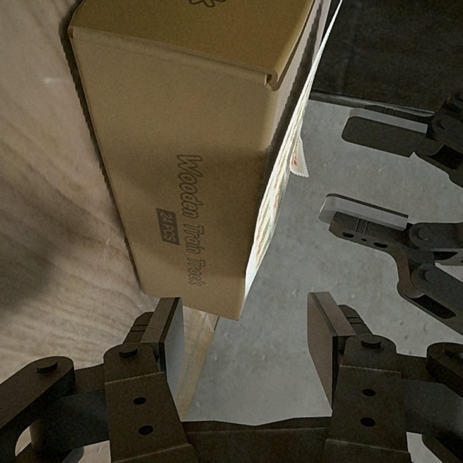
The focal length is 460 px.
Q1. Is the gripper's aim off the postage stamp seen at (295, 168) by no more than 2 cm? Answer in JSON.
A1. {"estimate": false}

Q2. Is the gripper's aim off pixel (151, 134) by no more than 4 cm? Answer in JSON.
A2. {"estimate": false}

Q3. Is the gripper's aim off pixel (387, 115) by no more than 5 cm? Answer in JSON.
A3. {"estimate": false}

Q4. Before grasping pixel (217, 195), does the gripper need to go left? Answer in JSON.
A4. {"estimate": true}

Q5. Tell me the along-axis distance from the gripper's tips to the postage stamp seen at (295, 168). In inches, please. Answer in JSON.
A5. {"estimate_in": 3.5}

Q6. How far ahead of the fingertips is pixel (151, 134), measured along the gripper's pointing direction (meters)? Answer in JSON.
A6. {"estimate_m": 0.025}

